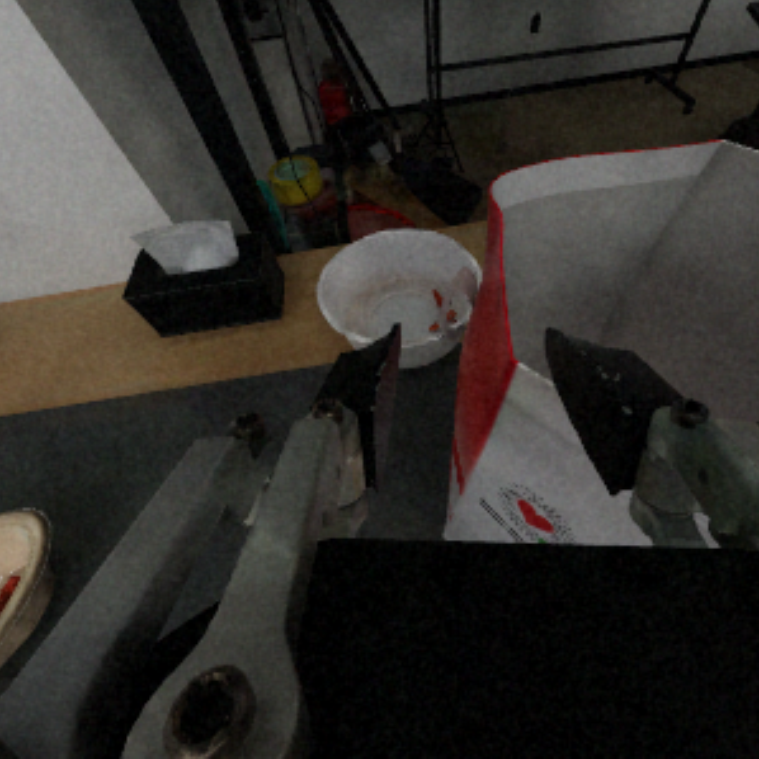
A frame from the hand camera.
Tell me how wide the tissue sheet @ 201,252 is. 72 millimeters.
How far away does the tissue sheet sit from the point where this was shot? 586 millimeters.
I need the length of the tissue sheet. 125 millimeters.
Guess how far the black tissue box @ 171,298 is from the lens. 579 millimeters.
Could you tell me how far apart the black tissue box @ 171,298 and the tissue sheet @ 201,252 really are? 82 millimeters.
